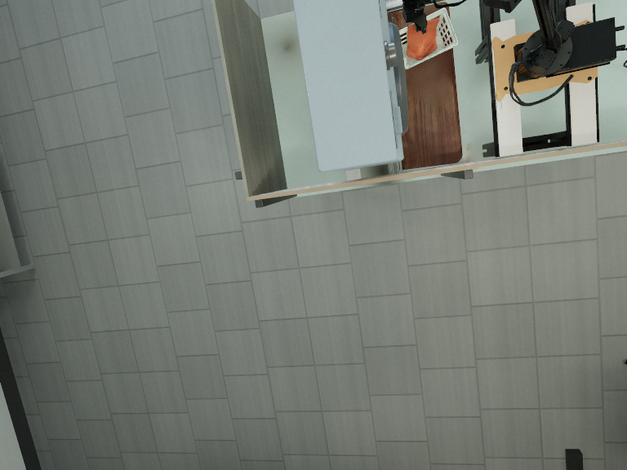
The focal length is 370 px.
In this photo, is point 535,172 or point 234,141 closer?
point 535,172

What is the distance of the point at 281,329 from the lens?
223.6 cm

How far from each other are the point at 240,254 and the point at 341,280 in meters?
0.619

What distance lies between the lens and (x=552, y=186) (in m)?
1.818

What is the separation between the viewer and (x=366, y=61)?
628 millimetres

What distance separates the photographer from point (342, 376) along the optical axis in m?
2.213

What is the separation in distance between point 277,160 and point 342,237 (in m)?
0.950

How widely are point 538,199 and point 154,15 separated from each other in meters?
2.263

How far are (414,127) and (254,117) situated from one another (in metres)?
0.462

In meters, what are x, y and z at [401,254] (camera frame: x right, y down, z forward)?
(0.479, 0.109, 2.019)

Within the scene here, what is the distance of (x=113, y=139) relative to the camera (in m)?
2.228

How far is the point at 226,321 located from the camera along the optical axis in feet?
7.544

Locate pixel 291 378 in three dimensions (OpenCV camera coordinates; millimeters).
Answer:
(-139, 884, 2282)

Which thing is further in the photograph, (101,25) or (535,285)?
(101,25)

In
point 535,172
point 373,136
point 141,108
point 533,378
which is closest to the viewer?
point 373,136

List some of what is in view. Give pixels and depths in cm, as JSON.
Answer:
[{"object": "white basket", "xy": [442, 47], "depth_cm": 102.7}]

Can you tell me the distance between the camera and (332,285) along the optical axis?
2125 mm

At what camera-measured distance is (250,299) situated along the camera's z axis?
224.1 cm
